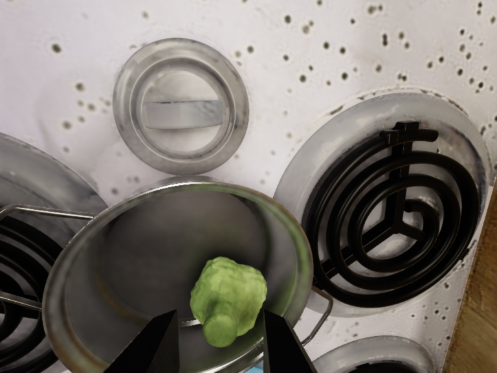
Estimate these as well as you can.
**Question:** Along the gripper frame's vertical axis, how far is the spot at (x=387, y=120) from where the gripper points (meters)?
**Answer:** up 0.083 m

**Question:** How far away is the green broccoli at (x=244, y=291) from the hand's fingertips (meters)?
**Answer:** roughly 0.023 m

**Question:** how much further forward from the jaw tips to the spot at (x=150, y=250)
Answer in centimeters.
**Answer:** roughly 2.6 cm

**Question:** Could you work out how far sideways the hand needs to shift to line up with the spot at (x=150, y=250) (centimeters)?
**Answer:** left 3.5 cm

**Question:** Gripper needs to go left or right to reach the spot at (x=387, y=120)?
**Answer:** right

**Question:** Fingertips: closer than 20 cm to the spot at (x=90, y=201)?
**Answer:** yes

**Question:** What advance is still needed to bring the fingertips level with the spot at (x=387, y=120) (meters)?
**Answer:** roughly 0.038 m

